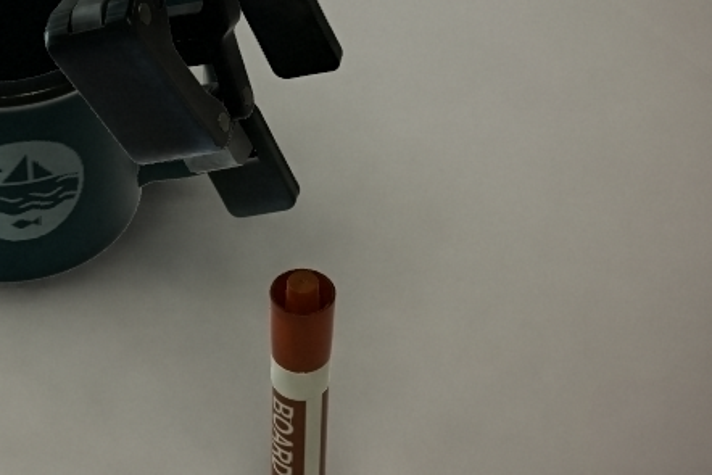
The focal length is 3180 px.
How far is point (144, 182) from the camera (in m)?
1.128
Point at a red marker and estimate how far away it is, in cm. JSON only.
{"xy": [302, 443], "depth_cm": 97.2}
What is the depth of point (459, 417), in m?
1.065
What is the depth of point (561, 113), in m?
1.172
